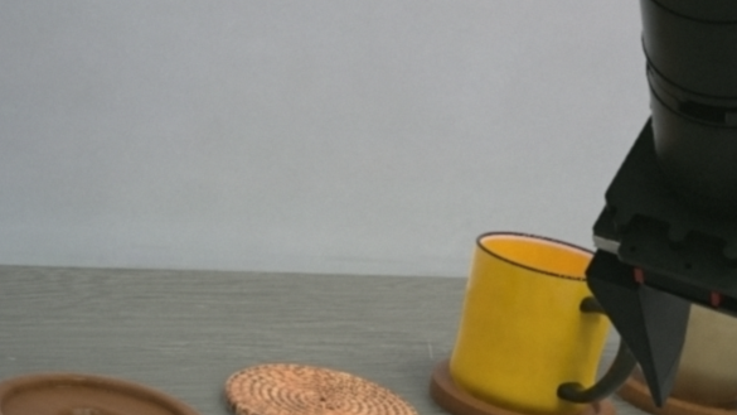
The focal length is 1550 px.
- Please give distance of the surface at column 722, row 360 from the surface at column 34, row 292. Answer in cm. Digits only.
= 41.2
- Please give distance of the surface at column 377, row 326 from the surface at column 198, row 380. Answer in cm. Digits only.
= 18.7
- Please give distance of the surface at column 692, row 140 from the surface at column 274, row 406. Answer in cm. Digits only.
= 37.2
- More than 200 cm between the camera and the surface at column 722, row 360? Answer yes or no.
= No.
- Give me the range from the camera to the surface at column 692, row 140. Answer in cm. Digits only.
= 49.0
- In this picture, how far from the camera is the surface at column 354, row 397, in cm? Digits only.
= 84.2
- Report the depth value at the surface at column 198, row 380. Answer in cm. Digits only.
= 84.1
- Depth-wise, which is further back, the surface at column 377, row 326 or the surface at column 274, row 406?
= surface at column 377, row 326
